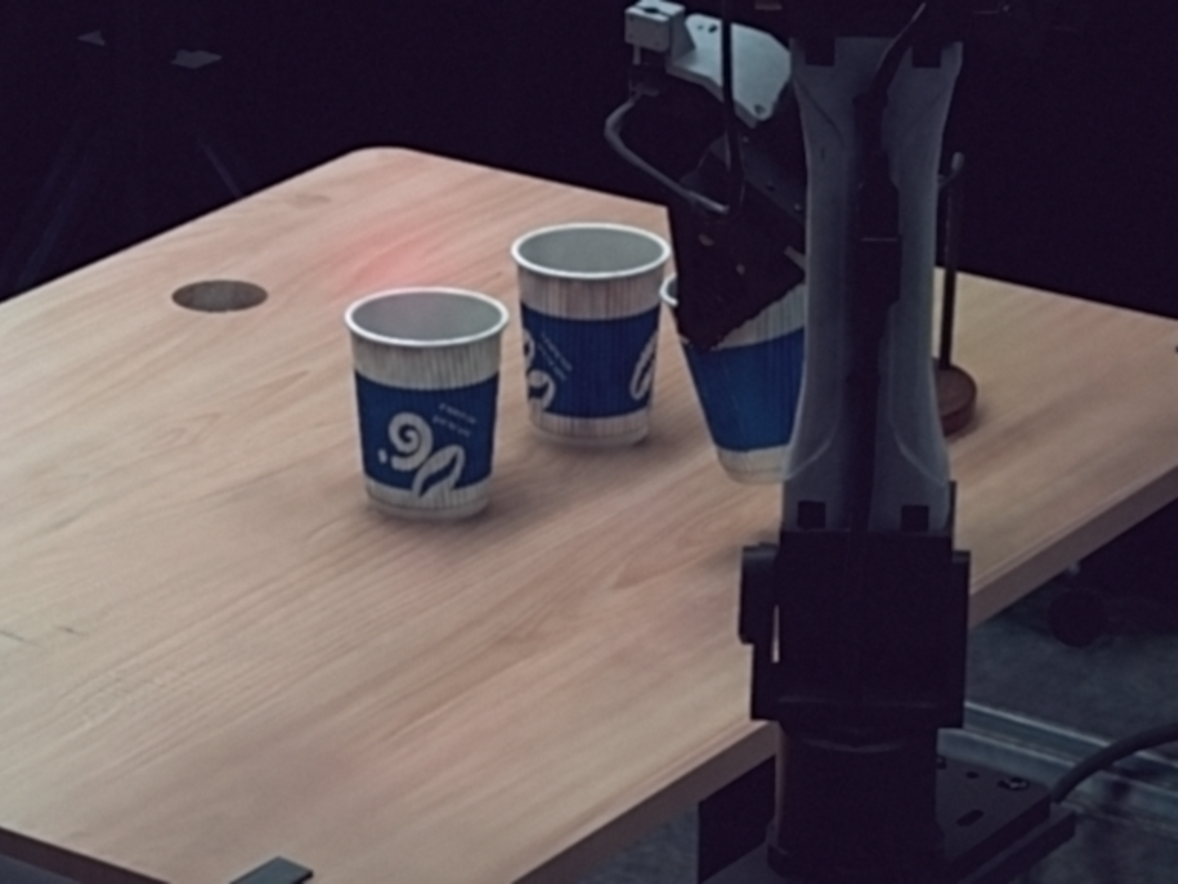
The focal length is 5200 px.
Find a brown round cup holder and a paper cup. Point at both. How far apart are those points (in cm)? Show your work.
Brown round cup holder: at (953, 412), depth ≈ 249.3 cm
Paper cup: at (605, 329), depth ≈ 245.6 cm
Offset across the image ≈ 17.3 cm
Depth offset = 249.3 - 245.6 = 3.7 cm
Distance = sqrt(offset across the image^2 + depth offset^2) = sqrt(17.3^2 + 3.7^2) = 17.7 cm
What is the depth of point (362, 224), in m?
2.797
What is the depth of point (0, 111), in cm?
389.5
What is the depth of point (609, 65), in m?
3.892
